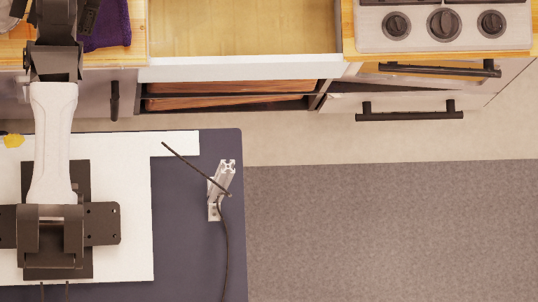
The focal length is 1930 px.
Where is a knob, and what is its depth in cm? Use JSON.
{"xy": [394, 26], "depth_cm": 313.4}
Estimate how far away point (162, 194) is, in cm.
308.9
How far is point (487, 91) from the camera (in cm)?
350.3
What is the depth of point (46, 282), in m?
3.042
